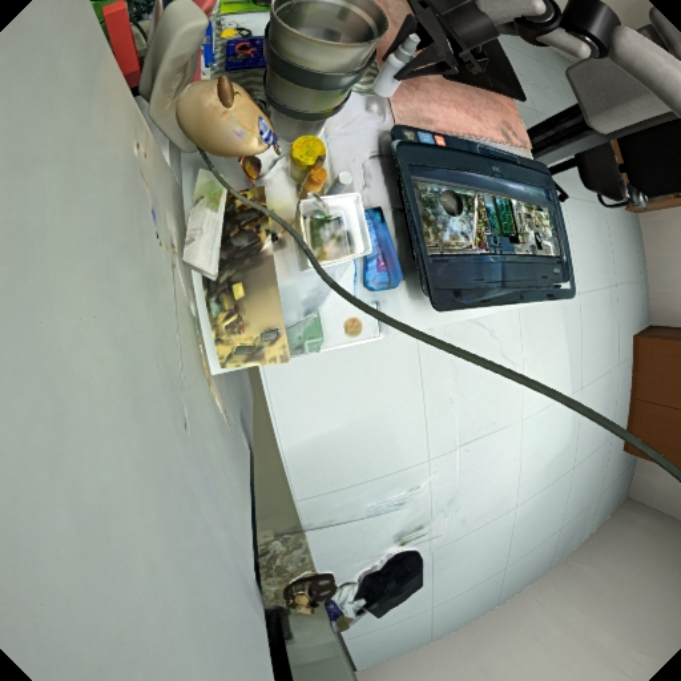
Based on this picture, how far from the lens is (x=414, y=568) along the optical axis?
130.0cm

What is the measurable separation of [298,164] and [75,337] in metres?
0.284

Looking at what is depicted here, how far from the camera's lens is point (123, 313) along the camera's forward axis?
0.133 metres

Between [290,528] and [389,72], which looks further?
[290,528]

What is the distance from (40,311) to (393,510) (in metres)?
1.489

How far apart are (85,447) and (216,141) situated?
21.2 cm

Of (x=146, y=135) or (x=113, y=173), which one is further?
(x=146, y=135)

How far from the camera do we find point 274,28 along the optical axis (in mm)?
160

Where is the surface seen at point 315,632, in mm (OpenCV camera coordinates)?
(-113, 1336, 1009)

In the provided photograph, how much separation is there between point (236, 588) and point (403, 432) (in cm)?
115.4

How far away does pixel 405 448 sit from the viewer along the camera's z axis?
1271 mm

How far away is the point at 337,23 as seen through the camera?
0.660 feet

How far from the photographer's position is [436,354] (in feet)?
4.171

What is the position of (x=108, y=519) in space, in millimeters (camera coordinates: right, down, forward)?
(-79, 61, 75)

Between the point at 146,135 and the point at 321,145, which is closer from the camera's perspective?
the point at 146,135

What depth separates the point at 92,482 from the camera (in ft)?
0.243

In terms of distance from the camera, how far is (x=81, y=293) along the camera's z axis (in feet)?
0.304
